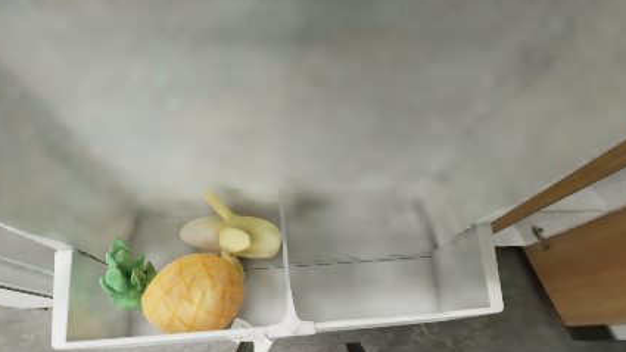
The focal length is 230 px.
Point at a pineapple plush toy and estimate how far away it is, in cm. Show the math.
Location: (184, 299)
Edge pixels: (100, 278), (241, 303)
Apparent span = sqrt((241 - 100)**2 + (303 - 278)**2) = 143 px
Actual span ~ 14.2 cm
Depth = focal length * actual span / apparent span = 230 * 14.2 / 143 = 22.8 cm
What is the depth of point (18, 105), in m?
0.182
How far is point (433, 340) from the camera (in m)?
1.023
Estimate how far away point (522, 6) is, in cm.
15.6
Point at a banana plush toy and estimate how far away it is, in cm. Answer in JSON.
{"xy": [252, 236], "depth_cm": 27.6}
